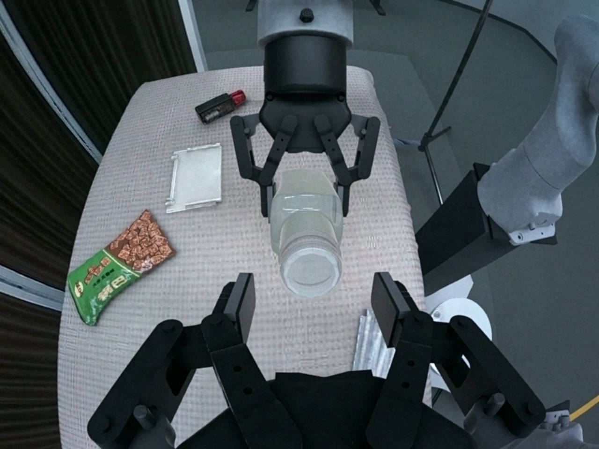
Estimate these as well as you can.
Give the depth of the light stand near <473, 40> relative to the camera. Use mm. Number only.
645
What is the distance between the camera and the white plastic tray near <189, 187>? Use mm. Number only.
448
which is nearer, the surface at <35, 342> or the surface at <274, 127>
surface at <274, 127>
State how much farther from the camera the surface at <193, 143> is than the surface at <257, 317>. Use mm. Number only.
136
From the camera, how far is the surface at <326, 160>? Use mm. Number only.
476
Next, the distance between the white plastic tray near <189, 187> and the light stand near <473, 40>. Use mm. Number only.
977
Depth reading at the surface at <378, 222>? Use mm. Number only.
423
